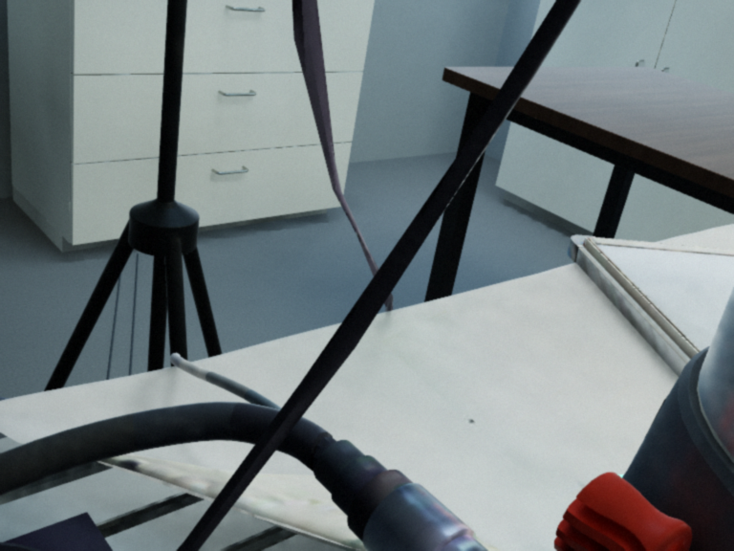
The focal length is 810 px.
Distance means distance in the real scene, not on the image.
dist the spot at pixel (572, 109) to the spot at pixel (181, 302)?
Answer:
80 centimeters
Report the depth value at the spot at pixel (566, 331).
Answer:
59 centimeters
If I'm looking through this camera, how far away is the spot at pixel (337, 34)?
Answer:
237 centimeters
